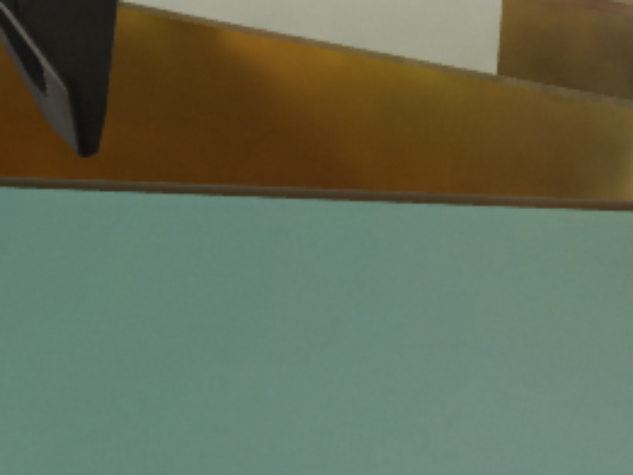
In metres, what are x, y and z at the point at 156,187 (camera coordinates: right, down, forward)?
(-0.017, -0.005, 0.198)

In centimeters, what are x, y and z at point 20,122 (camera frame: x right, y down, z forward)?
(-9.1, -3.5, 55.9)

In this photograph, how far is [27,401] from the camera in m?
0.179

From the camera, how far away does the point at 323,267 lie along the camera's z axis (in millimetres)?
189

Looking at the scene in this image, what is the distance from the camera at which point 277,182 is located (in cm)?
54.3

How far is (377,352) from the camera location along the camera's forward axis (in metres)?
0.182

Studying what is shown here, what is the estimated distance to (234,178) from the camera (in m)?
0.547

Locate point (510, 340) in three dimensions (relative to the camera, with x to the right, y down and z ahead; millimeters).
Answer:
(19, 10, 183)

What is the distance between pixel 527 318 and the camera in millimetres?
185

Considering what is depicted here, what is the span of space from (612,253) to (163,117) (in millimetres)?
357

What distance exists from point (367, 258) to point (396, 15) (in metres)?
1.152

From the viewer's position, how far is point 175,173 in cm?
55.4

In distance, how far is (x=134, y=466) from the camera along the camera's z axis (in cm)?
17.4

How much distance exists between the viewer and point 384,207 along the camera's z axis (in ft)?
0.639
